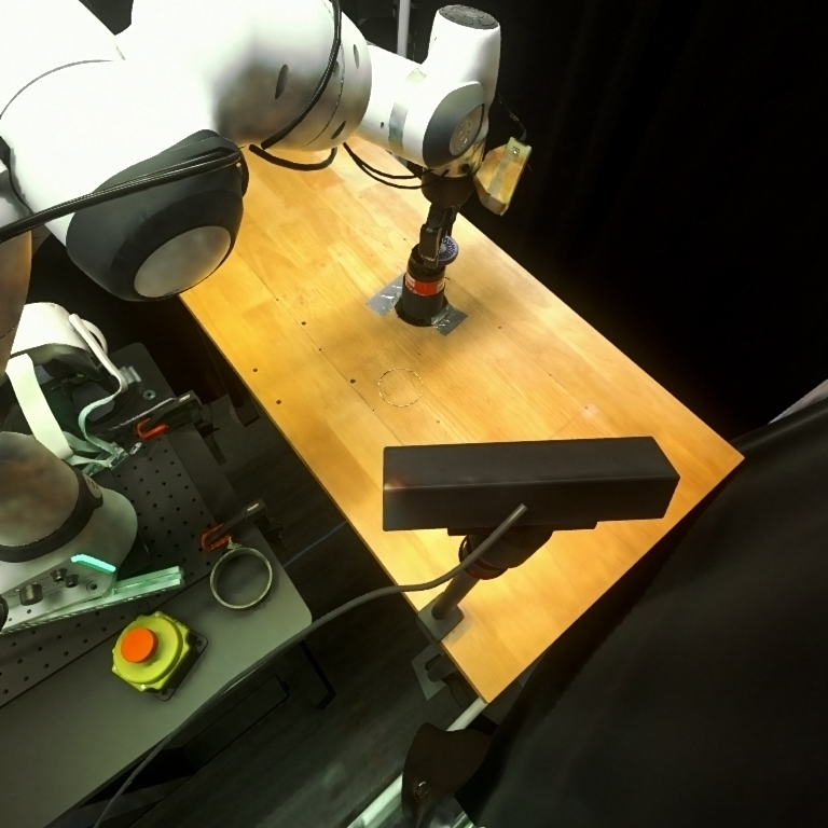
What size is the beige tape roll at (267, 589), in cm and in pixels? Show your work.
Physical size ≈ 8.5 cm
Edges: (215, 565), (269, 592)
Size in the image = √((269 - 215)² + (592 - 565)²) = 60 px
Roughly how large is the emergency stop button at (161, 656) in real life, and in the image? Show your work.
Physical size ≈ 10.3 cm
Edges: (124, 630), (187, 674)
Size in the image = √((187 - 124)² + (674 - 630)²) = 77 px
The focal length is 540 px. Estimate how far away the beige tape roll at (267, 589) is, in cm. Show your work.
Distance from the camera = focal length · physical size / size in the image = 540 · 8.5 / 60 = 76.5 cm
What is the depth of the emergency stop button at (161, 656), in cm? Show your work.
Distance from the camera = focal length · physical size / size in the image = 540 · 10.3 / 77 = 72.2 cm
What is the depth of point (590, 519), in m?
0.337
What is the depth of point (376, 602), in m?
1.589
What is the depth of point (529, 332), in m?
1.026
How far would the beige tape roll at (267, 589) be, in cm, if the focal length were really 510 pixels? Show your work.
Distance from the camera = focal length · physical size / size in the image = 510 · 8.5 / 60 = 72.2 cm
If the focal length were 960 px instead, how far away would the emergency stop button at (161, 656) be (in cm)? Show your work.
Distance from the camera = focal length · physical size / size in the image = 960 · 10.3 / 77 = 128.4 cm
